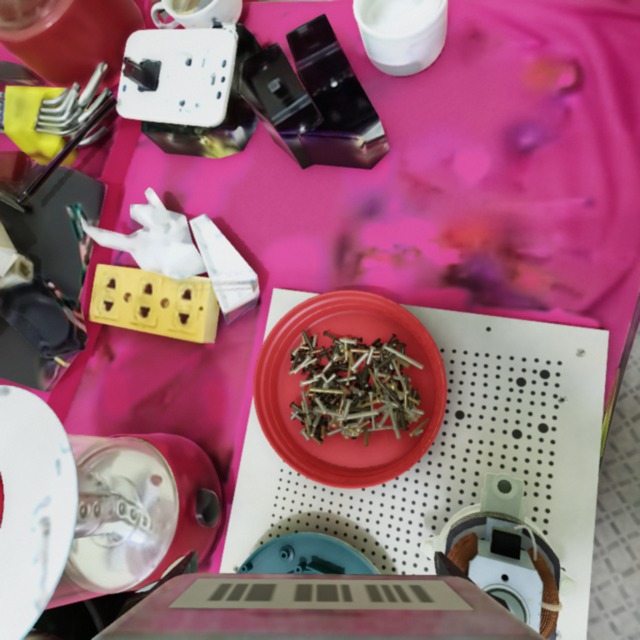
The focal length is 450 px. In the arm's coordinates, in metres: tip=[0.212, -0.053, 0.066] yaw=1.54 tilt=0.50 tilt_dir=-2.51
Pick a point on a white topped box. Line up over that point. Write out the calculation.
White topped box: pixel (178, 67)
Where the gripper would land: (384, 499)
Offset right in the picture: about -0.169 m
Offset up in the picture: about 0.371 m
Picture right, in the arm's axes = (cos(yaw), sin(yaw)) = (cos(1.54), sin(1.54)) = (0.031, 1.000)
Picture up, in the arm's axes = (-sin(yaw), cos(yaw)) = (-1.000, 0.031)
Move = offset right * picture right + offset up * picture up = -0.169 * (0.031, 1.000) + 0.371 * (-1.000, 0.031) = (-0.376, -0.157) m
Target = tip + move = (0.212, -0.053) + (-0.376, -0.157) = (-0.164, -0.210) m
Length of the move = sqrt((-0.376)^2 + (-0.157)^2) = 0.407 m
Lined up before moving (within 0.02 m)? 0.407 >= 0.02, so no
